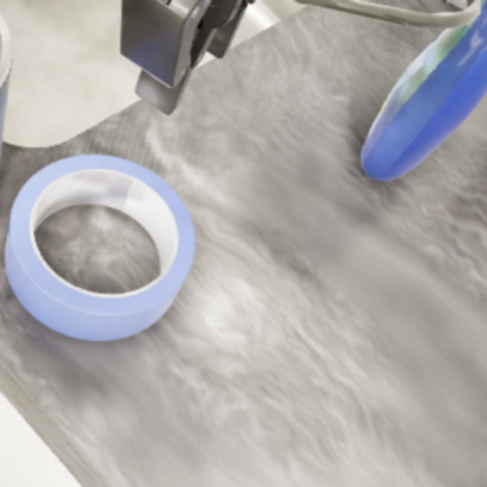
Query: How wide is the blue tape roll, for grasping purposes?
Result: 4.0 inches
